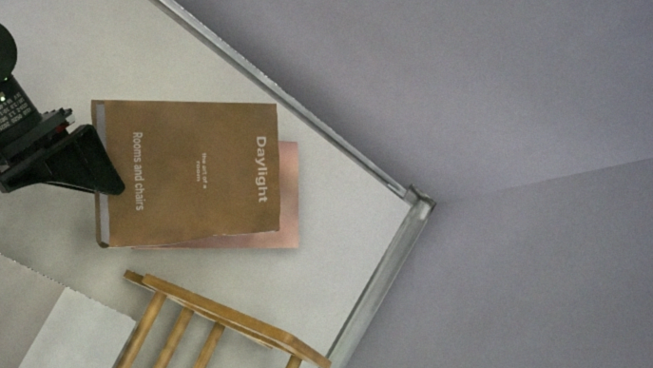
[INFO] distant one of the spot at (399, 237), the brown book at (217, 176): the spot at (399, 237)
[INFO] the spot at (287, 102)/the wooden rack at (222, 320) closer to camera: the wooden rack at (222, 320)
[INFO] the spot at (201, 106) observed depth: 77.7 centimeters
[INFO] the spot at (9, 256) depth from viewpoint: 85.0 centimeters
